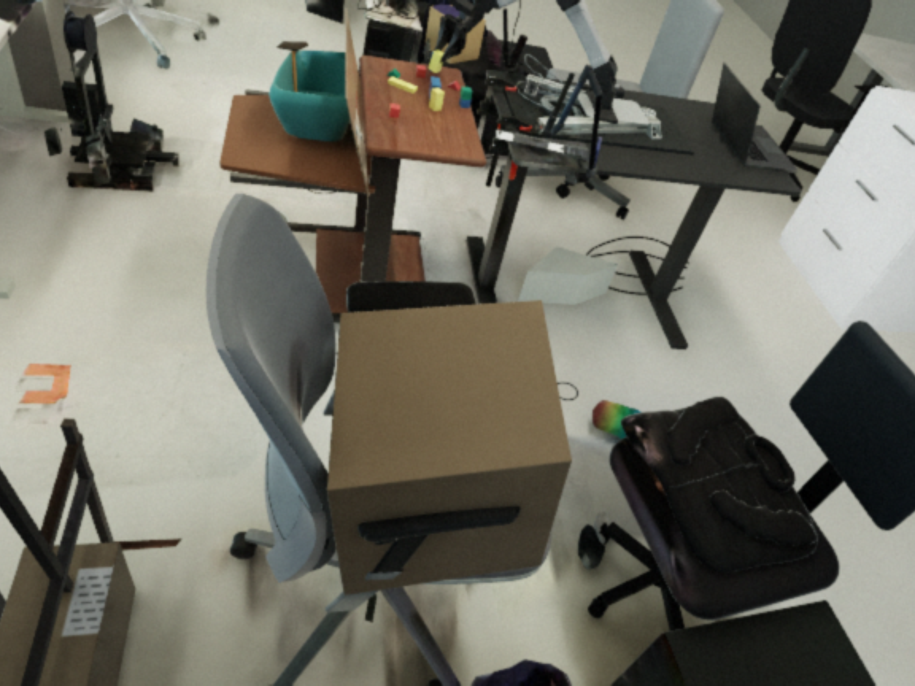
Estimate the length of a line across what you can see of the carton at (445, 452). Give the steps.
Physical size ≈ 49.4 cm
Edges: (424, 308), (464, 576)
Size in the image = √((464 − 424)² + (576 − 308)²) = 271 px
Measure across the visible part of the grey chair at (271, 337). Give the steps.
Physical size ≈ 67.1 cm
Edges: (258, 198), (296, 579)
Size in the image = √((296 − 258)² + (579 − 198)²) = 383 px
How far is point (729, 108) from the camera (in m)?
2.340
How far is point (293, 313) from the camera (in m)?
1.211
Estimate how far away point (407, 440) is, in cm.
103.5
